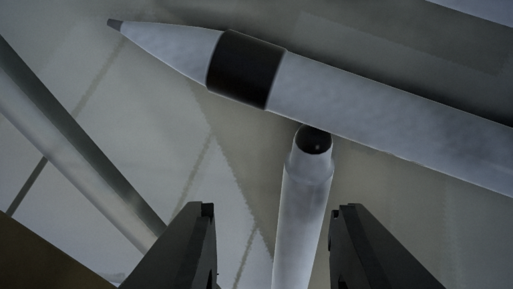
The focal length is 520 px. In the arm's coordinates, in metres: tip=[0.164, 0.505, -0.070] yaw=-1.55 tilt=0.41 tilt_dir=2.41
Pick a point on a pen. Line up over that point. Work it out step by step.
Pen: at (289, 255)
Spot straight below the gripper: (283, 193)
Gap right in the image ~ 0.004 m
Gap up in the image ~ -0.023 m
Image right, in the arm's axes = (cos(yaw), sin(yaw)) = (cos(-1.55), sin(-1.55)) = (0.021, -1.000)
Image up, in the arm's axes = (-sin(yaw), cos(yaw)) = (1.000, 0.021)
Move = gap right * image right + gap up * image up = 0.004 * (0.021, -1.000) + (-0.023) * (1.000, 0.021) = (-0.023, -0.004) m
Goal = tip + move = (0.164, 0.505) + (-0.023, -0.004) = (0.141, 0.501) m
Length of the move = sqrt((-0.023)**2 + (-0.004)**2) = 0.023 m
Lined up already (within 0.02 m)? 0.023 >= 0.02, so no
